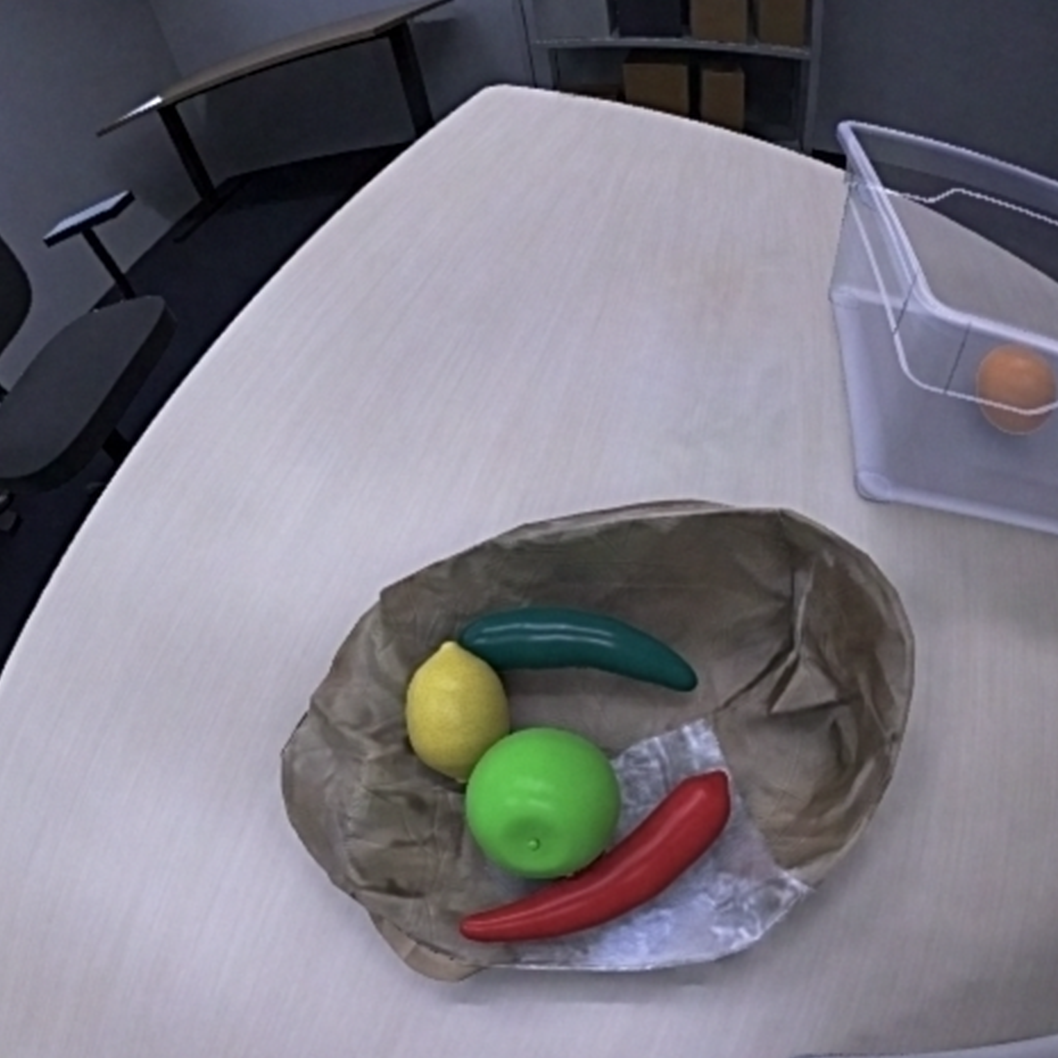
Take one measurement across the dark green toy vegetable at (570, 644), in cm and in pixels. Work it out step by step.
Physical span: about 7.4 cm
Opposite edges: (460, 633), (680, 655)
Span in the image = sqrt((680 - 460)^2 + (655 - 633)^2) = 221 px
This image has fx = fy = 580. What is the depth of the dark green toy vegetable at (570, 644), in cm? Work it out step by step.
Distance = focal length * physical span / span in the image = 580 * 7.4 / 221 = 19.4 cm
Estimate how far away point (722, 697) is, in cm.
18.5
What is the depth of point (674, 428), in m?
0.25
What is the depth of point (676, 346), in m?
0.28
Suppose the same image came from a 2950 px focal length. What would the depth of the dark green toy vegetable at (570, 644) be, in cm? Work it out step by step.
Distance = focal length * physical span / span in the image = 2950 * 7.4 / 221 = 98.8 cm
